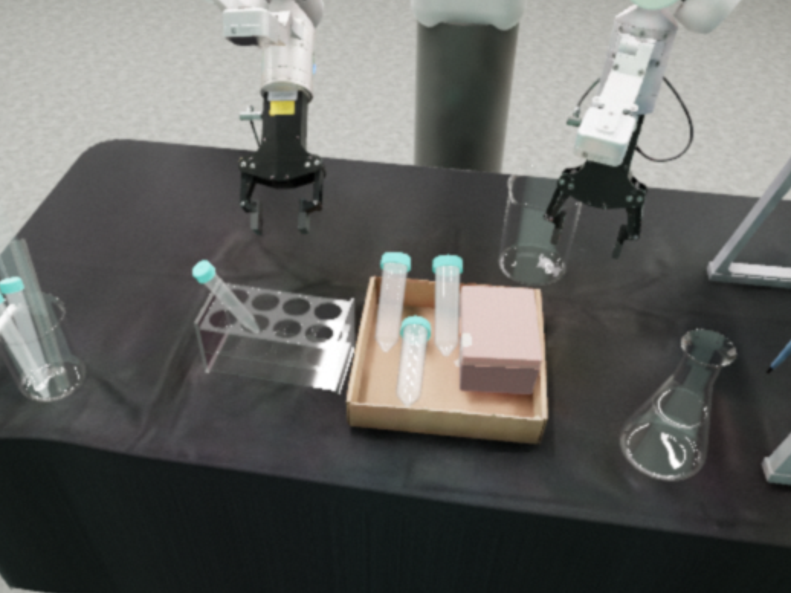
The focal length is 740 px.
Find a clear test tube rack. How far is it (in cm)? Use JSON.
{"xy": [290, 353], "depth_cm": 84.1}
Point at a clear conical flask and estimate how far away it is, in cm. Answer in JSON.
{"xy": [668, 421], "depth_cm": 69.6}
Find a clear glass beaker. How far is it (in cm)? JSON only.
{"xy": [35, 376], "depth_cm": 76.0}
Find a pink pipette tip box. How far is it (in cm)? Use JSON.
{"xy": [507, 341], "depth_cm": 78.7}
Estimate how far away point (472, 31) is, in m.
1.159
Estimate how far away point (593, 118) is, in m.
0.621
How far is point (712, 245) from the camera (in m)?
0.998
